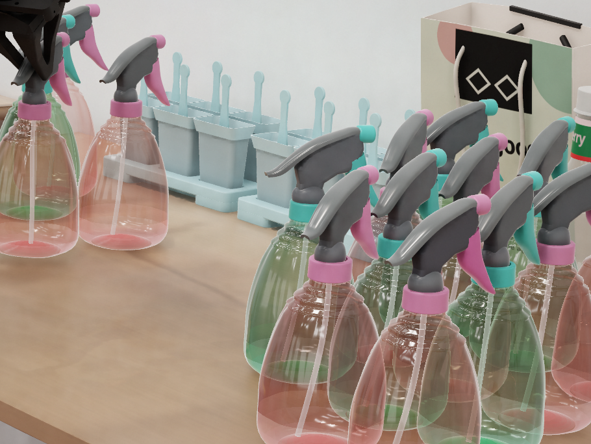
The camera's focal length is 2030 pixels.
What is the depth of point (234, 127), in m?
2.08
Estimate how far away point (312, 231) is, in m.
1.33
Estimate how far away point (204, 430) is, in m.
1.43
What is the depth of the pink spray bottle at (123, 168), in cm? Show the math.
True span ≈ 12.2 cm
Edge pixels: (123, 117), (123, 250)
Span in pixels = 250 − 117 = 133 px
Depth = focal length × true span / span in pixels = 2030 × 12.2 / 133 = 186.2 cm
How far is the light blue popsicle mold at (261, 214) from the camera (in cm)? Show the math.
True span ≈ 2.5 cm
Edge pixels: (258, 226), (266, 202)
Span in pixels = √((266 − 258)² + (226 − 202)²) = 25 px
Depth = focal length × true span / span in pixels = 2030 × 2.5 / 25 = 203.0 cm
